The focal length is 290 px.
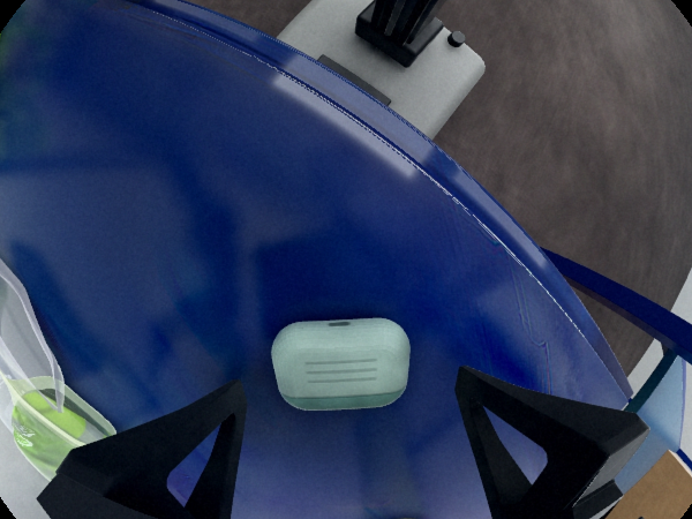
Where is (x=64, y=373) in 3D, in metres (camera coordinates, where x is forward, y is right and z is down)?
(0.136, -0.224, 0.088)

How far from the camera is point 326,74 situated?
0.098 meters

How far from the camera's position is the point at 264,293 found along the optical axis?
0.401 ft

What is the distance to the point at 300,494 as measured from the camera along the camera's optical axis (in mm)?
173

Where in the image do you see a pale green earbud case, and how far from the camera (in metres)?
[351, 375], 0.113 metres

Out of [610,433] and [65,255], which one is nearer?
[610,433]

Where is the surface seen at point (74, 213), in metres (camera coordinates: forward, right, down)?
(0.106, -0.148, -0.026)

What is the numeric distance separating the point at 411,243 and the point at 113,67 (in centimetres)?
17.1

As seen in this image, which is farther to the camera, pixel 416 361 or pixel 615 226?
pixel 615 226

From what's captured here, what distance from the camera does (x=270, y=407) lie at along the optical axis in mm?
142

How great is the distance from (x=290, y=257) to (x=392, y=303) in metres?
0.049

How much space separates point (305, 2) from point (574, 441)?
3.553 feet

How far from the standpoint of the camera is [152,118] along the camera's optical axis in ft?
0.319

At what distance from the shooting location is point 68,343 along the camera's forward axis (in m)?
0.128

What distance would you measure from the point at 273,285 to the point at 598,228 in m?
1.390

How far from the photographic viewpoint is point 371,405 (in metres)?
0.119

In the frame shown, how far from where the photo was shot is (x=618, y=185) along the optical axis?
86.0 cm

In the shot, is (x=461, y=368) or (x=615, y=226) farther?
(x=615, y=226)
